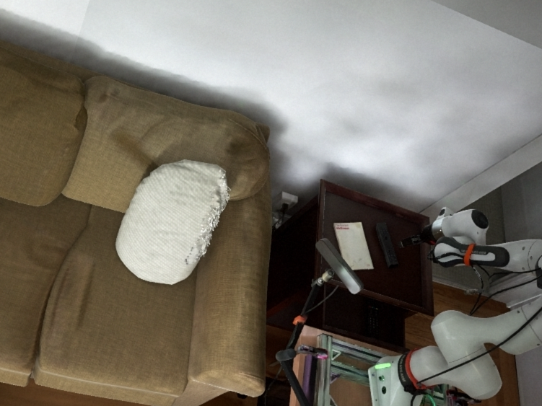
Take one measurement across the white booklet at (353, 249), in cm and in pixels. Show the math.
True size ≈ 18.6 cm
Edge pixels: (347, 222), (359, 269)
Size in the image = √((359 - 347)² + (269 - 222)²) = 49 px
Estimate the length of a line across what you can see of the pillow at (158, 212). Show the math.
True size ≈ 29.3 cm
Edge pixels: (130, 200), (211, 235)
Size in the image = √((211 - 130)² + (235 - 200)²) = 88 px
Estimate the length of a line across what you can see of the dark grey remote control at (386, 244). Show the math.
True size ≈ 18.1 cm
Edge pixels: (379, 222), (394, 268)
Size in the image = √((394 - 379)² + (268 - 222)²) = 48 px
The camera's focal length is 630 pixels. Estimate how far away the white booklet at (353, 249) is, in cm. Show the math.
Depth = focal length × true size / size in the image = 630 × 18.6 / 49 = 239.1 cm
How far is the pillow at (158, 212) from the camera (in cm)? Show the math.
Depth = focal length × true size / size in the image = 630 × 29.3 / 88 = 209.8 cm
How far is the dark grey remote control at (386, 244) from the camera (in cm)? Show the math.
Depth = focal length × true size / size in the image = 630 × 18.1 / 48 = 237.6 cm
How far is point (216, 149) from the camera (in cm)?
210.2
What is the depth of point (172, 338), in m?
2.098
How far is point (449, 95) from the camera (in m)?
2.088
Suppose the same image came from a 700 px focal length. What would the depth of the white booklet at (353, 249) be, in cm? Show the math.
Depth = focal length × true size / size in the image = 700 × 18.6 / 49 = 265.7 cm
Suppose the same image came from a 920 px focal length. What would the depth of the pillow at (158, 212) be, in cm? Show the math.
Depth = focal length × true size / size in the image = 920 × 29.3 / 88 = 306.3 cm
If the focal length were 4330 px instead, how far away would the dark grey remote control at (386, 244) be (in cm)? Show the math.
Depth = focal length × true size / size in the image = 4330 × 18.1 / 48 = 1632.8 cm
